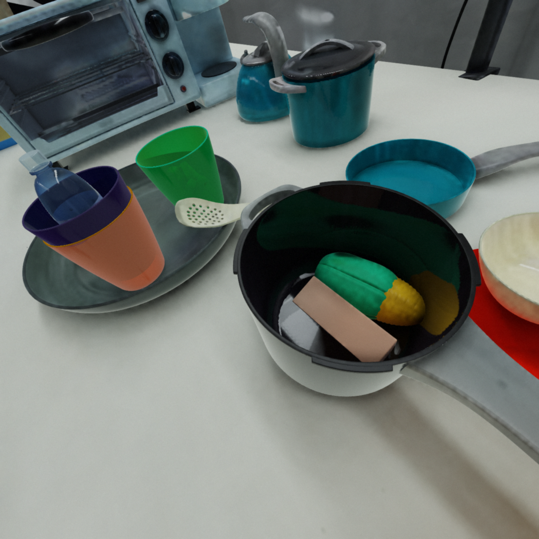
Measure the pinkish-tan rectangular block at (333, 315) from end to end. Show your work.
Physical size ≈ 4.7 cm
Opposite edges: (300, 290), (386, 356)
Size in pixels = √((386 − 300)² + (356 − 290)²) = 108 px
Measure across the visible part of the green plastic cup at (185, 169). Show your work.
Physical size ≈ 6.7 cm
Opposite edges: (149, 178), (215, 162)
Size in pixels = √((215 − 149)² + (178 − 162)²) = 68 px
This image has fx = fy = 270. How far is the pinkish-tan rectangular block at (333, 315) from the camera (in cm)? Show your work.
Depth = focal length × physical size ÷ size in pixels = 270 × 4.7 ÷ 108 = 11.8 cm
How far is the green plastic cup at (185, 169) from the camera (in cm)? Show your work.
Depth = focal length × physical size ÷ size in pixels = 270 × 6.7 ÷ 68 = 26.6 cm
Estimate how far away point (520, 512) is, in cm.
12.8
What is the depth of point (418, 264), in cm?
17.1
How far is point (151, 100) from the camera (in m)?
0.497
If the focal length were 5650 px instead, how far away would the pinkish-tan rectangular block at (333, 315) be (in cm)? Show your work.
Depth = focal length × physical size ÷ size in pixels = 5650 × 4.7 ÷ 108 = 245.9 cm
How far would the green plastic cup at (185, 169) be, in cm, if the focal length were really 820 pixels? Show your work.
Depth = focal length × physical size ÷ size in pixels = 820 × 6.7 ÷ 68 = 80.8 cm
